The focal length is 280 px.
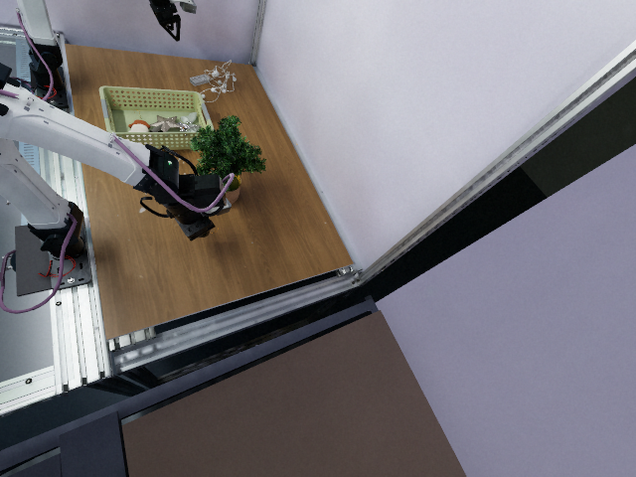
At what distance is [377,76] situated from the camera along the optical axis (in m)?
0.752

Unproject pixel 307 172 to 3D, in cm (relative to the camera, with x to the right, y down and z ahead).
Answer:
(-4.3, -27.1, 113.5)

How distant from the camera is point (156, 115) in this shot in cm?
98.3

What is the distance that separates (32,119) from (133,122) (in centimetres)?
63.2

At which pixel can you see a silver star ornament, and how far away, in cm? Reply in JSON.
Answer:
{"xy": [169, 124], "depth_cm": 96.1}

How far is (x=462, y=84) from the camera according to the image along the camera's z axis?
0.569 metres

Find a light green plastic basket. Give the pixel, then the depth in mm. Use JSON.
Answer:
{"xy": [125, 112], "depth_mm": 943}

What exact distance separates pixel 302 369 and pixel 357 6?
3.257ft

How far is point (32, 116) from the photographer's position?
14.62 inches

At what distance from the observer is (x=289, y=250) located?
35.51 inches

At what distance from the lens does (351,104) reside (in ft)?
2.828

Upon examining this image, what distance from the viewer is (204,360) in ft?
3.841

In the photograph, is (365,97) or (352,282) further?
(352,282)

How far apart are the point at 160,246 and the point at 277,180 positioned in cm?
46.1

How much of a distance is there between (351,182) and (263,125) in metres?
0.494

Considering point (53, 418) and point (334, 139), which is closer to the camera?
point (334, 139)

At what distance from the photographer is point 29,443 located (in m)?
0.514

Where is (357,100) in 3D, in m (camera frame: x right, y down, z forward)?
(0.118, -0.415, 0.836)

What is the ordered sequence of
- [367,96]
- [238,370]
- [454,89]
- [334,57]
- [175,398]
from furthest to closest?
1. [238,370]
2. [175,398]
3. [334,57]
4. [367,96]
5. [454,89]
